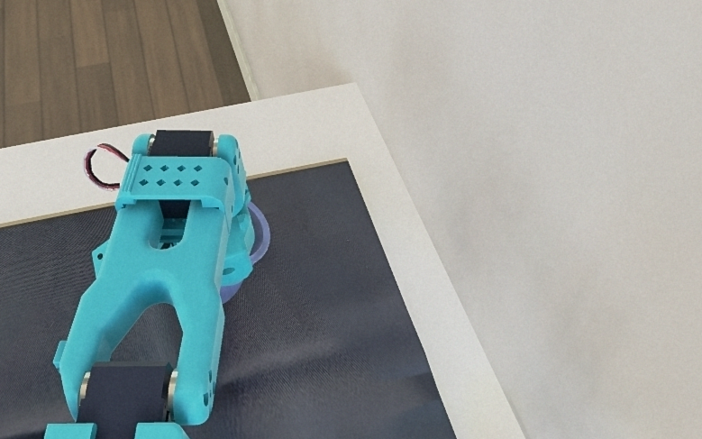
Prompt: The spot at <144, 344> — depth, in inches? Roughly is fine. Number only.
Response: 21

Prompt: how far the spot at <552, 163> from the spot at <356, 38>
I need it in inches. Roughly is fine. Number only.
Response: 14

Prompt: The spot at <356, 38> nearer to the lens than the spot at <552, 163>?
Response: no

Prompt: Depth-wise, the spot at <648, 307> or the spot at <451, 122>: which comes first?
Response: spot at <648, 307>

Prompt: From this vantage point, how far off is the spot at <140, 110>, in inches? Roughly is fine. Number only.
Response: 66

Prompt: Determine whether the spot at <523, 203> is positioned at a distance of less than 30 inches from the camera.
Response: yes

